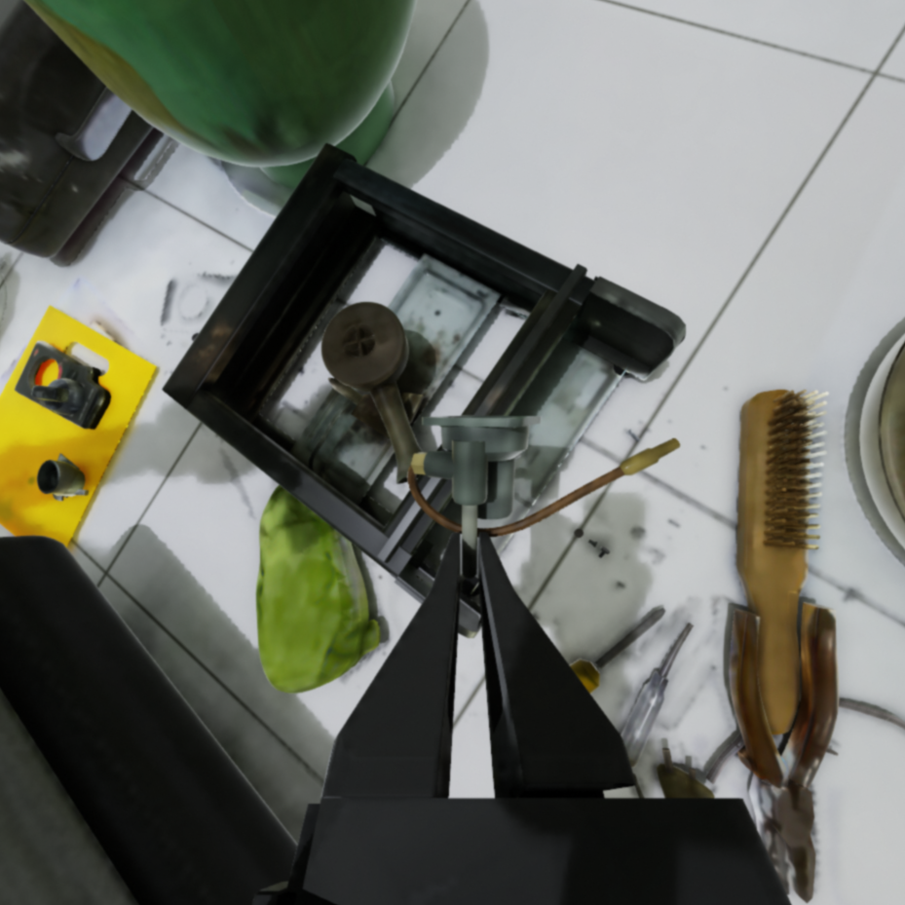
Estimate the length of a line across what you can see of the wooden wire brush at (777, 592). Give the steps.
True size ≈ 25.8 cm
Opposite edges: (773, 734), (785, 389)
Apparent size = √((785 − 773)² + (734 − 389)²) = 345 px
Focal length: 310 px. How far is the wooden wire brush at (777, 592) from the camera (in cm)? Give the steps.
Depth = focal length × true size / apparent size = 310 × 25.8 / 345 = 23.2 cm
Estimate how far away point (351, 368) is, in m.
0.25
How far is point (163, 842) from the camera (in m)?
0.19
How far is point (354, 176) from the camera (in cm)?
25.7
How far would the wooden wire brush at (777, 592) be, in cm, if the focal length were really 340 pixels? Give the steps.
Depth = focal length × true size / apparent size = 340 × 25.8 / 345 = 25.4 cm
